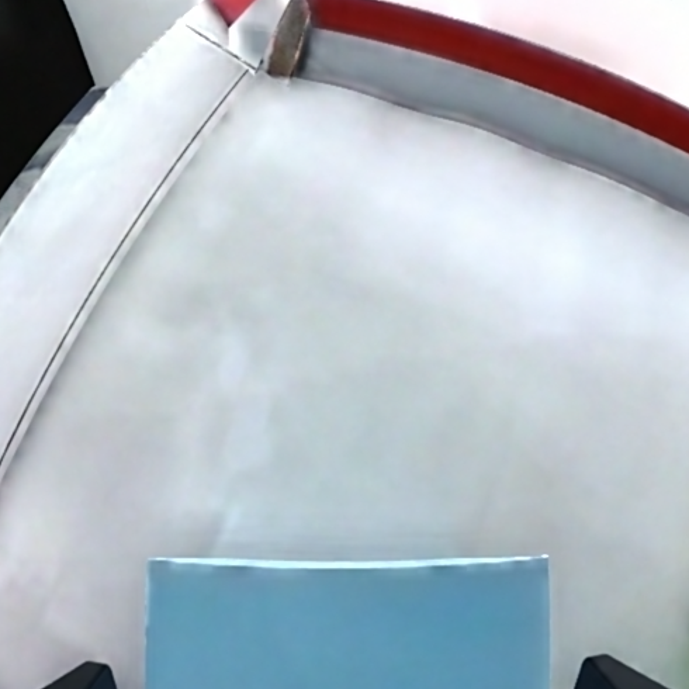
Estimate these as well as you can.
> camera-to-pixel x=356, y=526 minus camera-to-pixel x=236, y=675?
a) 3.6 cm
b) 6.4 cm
b
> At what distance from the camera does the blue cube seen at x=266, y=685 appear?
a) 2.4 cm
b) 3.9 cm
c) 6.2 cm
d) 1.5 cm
c
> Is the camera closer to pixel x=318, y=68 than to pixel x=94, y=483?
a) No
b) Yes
a
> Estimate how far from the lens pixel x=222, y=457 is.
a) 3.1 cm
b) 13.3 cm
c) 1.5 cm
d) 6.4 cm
b
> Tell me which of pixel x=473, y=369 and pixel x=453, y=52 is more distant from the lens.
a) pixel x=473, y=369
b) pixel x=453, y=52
b
